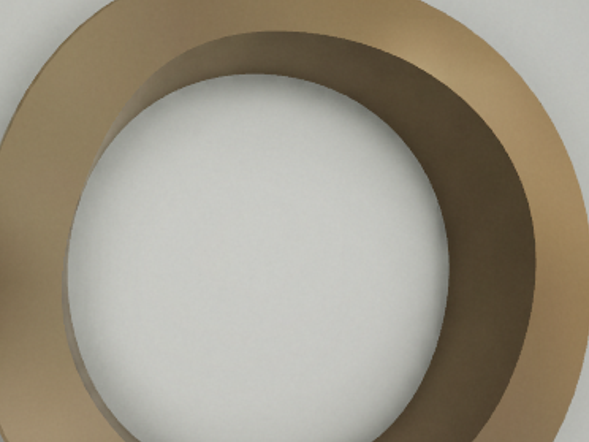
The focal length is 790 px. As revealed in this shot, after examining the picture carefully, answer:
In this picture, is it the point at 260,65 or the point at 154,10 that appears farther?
the point at 260,65

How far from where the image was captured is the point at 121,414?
137mm

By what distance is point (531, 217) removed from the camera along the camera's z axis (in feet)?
0.44

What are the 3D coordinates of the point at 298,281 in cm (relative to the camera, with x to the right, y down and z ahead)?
(0.1, 1.1, 14.8)

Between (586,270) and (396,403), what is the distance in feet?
0.14

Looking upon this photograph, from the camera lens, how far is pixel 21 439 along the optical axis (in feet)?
0.35

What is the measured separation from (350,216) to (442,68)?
0.113 feet

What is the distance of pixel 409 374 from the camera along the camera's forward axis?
15.2 centimetres

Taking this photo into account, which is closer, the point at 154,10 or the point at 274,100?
the point at 154,10

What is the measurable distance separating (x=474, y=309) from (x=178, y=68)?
0.07 metres

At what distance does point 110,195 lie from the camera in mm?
141

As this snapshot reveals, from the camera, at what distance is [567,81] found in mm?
168

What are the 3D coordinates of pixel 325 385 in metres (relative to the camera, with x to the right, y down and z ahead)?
(0.005, 0.030, 0.147)

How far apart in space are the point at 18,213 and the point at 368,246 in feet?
0.22

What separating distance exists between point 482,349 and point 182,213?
0.189 feet

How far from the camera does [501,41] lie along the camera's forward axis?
0.17m

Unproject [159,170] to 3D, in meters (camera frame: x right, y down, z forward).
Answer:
(-0.025, -0.009, 0.143)

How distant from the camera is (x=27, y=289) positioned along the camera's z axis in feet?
0.36

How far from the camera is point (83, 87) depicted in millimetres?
117

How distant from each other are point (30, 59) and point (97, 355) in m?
0.05
